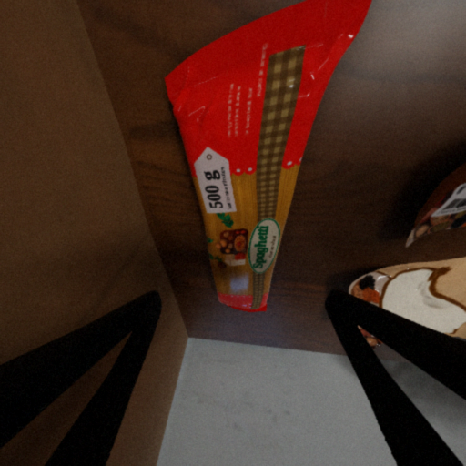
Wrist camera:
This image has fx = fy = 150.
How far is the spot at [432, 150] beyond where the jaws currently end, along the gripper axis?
approximately 2.7 in

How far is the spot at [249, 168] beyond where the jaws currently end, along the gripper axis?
approximately 1.9 in

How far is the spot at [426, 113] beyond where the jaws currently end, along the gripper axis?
approximately 2.5 in

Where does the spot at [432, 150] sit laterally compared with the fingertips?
right by 5.9 in

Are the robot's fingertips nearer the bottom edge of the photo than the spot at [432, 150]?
yes

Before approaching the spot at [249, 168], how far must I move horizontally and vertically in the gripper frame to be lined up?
right by 0.2 in, up by 2.7 in

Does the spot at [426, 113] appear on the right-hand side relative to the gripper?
yes

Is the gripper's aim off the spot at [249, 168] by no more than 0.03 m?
no

